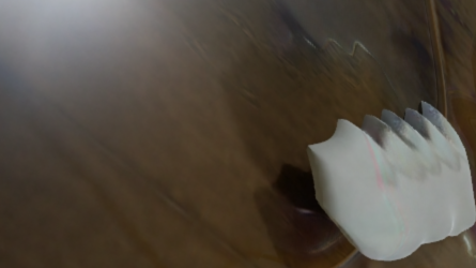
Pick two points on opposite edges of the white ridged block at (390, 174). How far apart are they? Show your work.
True size ≈ 9.9 cm
Opposite edges: (379, 120), (408, 254)
Size in the image = sqrt((408 - 379)^2 + (254 - 120)^2) = 137 px
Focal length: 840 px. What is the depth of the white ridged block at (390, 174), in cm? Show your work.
Distance = focal length * true size / size in the image = 840 * 9.9 / 137 = 60.7 cm
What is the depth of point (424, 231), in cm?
61.8
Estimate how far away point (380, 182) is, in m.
0.59
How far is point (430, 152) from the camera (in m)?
0.66
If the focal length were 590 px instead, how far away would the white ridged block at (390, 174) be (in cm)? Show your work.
Distance = focal length * true size / size in the image = 590 * 9.9 / 137 = 42.6 cm
